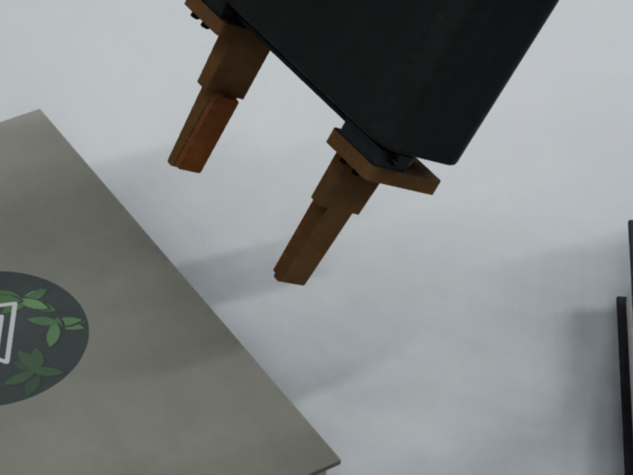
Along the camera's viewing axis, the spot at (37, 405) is 790 millimeters out.
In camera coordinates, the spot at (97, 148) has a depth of 965 millimeters.
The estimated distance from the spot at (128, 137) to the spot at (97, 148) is 15 millimeters.
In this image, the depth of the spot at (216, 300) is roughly 890 millimeters.
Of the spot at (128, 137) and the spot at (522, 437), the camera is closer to the spot at (522, 437).
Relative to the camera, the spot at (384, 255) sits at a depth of 914 millimeters.
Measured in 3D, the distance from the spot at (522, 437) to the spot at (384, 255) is 117 millimeters.
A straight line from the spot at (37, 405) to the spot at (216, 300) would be 122 millimeters long.
